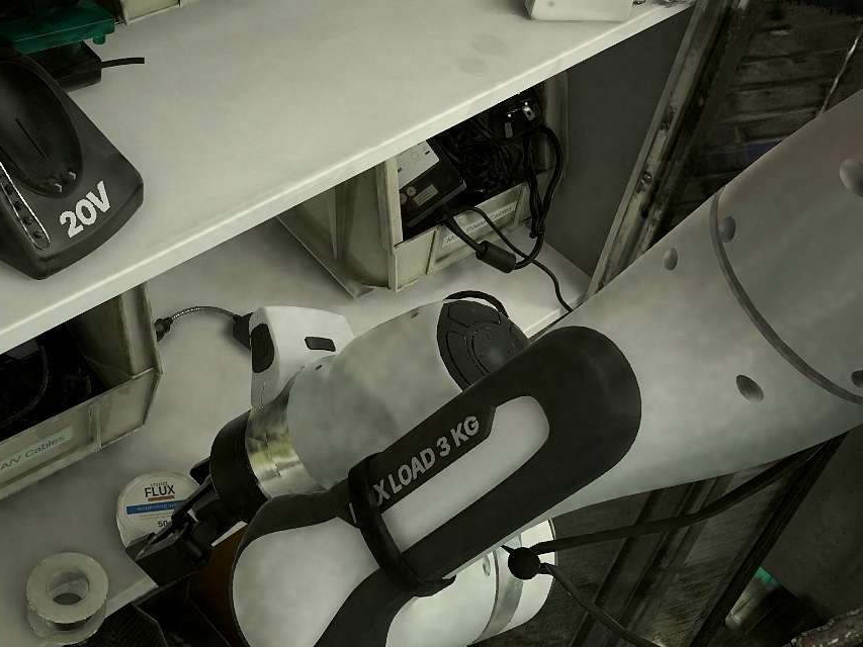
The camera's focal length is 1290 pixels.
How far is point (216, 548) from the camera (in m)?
1.162
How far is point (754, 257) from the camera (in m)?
0.481
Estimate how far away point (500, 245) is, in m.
1.181
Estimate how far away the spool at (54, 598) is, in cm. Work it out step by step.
True span ≈ 5.0 cm
Endpoints: (27, 598), (105, 598)
Apparent span = 105 - 27 = 78 px
Distance = focal length · true span / apparent span = 1290 · 5.0 / 78 = 82.7 cm
